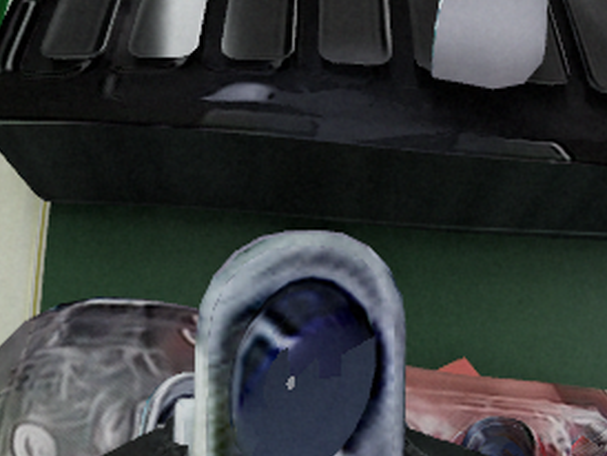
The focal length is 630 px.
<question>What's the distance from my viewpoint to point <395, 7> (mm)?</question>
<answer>220 mm</answer>
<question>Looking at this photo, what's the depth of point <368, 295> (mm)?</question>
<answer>71 mm</answer>
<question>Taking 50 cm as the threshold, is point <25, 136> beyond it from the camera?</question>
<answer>Nope</answer>
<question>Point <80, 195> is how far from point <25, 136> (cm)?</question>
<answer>4.0 cm</answer>
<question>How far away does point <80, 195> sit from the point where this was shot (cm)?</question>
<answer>22.7 cm</answer>
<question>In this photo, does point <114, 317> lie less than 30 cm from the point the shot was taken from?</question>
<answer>Yep</answer>
